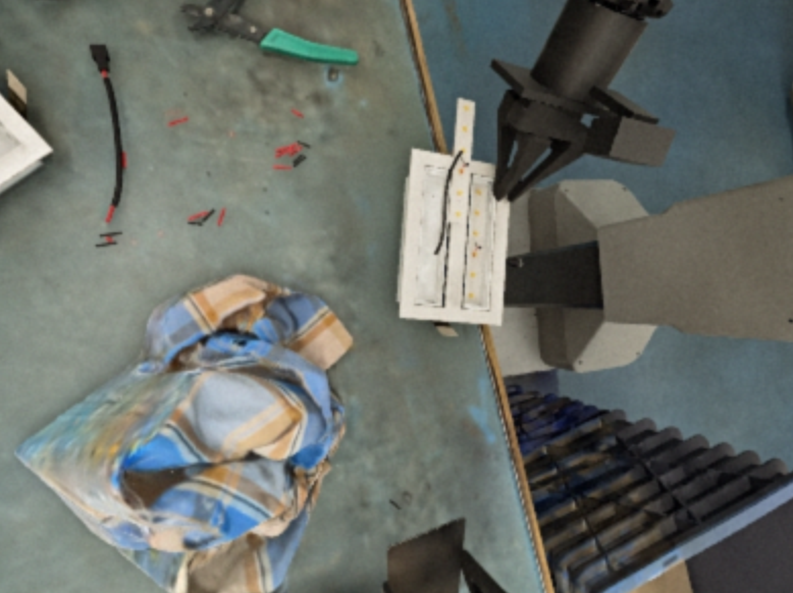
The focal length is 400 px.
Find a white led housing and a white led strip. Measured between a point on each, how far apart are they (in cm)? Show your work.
White led housing: pixel (480, 298), depth ≈ 39.0 cm
White led strip: pixel (461, 184), depth ≈ 37.3 cm
Gap across the image ≈ 10.8 cm
Depth gap = 39.0 − 37.3 = 1.7 cm
Distance = √(gap across the image² + depth gap²) = √(10.8² + 1.7²) = 10.9 cm
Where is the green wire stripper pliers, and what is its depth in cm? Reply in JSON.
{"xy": [213, 17], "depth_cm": 34.6}
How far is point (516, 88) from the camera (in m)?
0.289
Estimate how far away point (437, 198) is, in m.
0.379
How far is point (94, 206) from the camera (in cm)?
32.8
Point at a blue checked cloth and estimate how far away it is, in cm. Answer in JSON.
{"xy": [263, 428], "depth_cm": 25.2}
